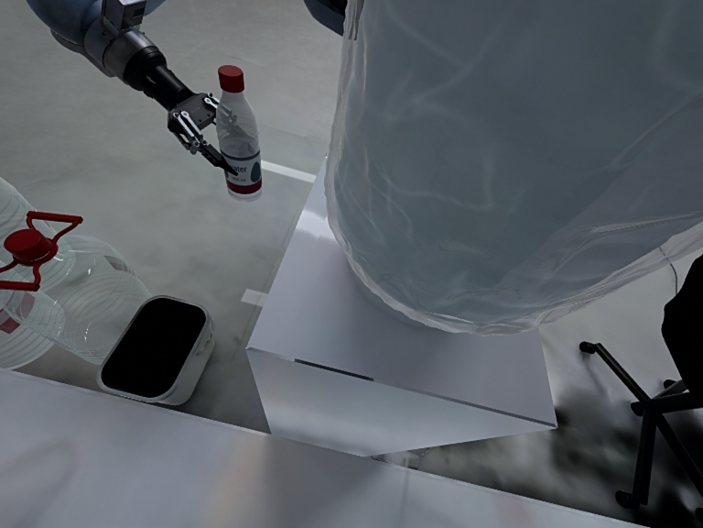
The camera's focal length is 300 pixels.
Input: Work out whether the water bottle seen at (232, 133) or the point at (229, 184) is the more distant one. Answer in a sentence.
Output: I think the point at (229, 184).
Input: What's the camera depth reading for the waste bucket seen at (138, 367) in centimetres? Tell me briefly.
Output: 90.2 cm, roughly.
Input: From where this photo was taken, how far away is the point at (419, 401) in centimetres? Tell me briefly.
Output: Somewhere near 29.2 cm.
